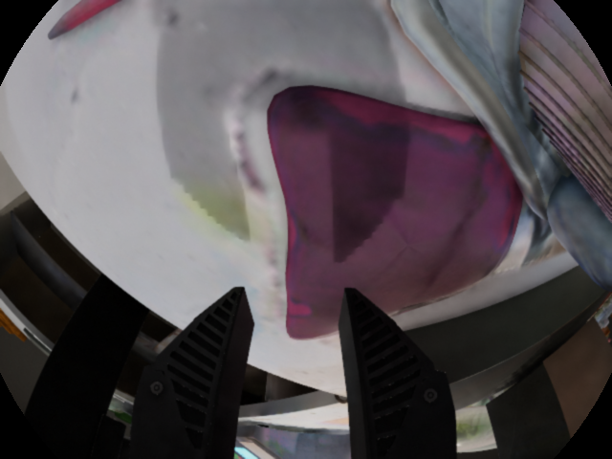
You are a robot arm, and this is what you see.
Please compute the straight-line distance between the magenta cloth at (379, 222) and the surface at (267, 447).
around 59.0 centimeters

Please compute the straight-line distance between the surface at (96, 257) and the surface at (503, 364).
around 33.4 centimeters

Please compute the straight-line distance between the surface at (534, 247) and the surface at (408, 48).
around 17.4 centimeters

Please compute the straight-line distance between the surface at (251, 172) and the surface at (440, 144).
around 8.1 centimeters

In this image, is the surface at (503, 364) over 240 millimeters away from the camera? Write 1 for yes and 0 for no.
0

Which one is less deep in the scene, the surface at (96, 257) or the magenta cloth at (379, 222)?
the magenta cloth at (379, 222)

